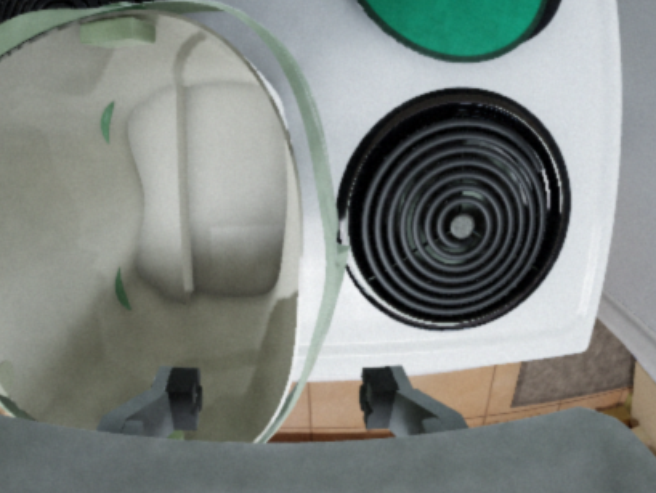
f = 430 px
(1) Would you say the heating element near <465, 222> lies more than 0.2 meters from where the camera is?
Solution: Yes
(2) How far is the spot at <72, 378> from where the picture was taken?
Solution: ~0.267 meters
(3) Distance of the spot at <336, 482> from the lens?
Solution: ~0.090 meters
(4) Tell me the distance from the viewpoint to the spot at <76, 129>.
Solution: ~0.268 meters
